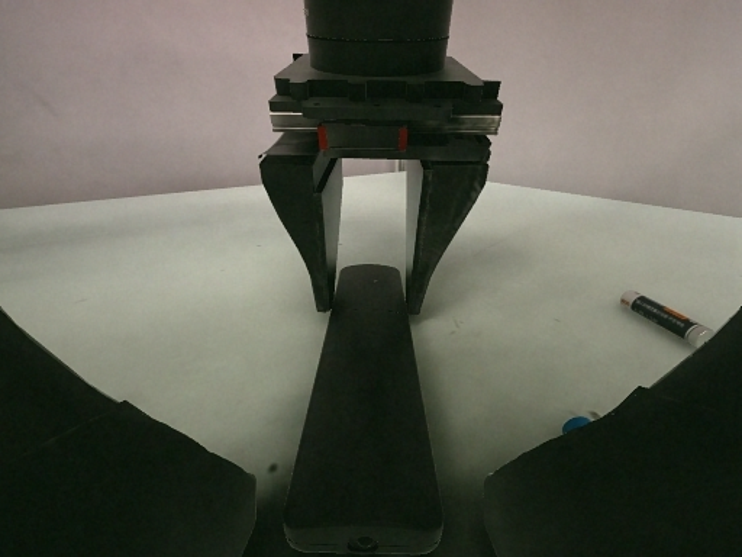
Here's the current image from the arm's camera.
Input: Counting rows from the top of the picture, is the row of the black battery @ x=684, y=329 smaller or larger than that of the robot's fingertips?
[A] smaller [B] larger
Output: [A] smaller
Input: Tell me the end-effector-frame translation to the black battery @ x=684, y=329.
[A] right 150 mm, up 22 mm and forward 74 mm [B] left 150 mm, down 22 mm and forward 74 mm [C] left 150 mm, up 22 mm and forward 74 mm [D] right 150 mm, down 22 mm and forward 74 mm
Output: [A] right 150 mm, up 22 mm and forward 74 mm
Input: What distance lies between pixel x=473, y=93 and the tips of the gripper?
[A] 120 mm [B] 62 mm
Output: [A] 120 mm
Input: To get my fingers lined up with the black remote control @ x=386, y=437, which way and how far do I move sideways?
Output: Right 5 mm
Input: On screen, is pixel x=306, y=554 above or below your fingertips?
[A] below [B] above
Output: [A] below
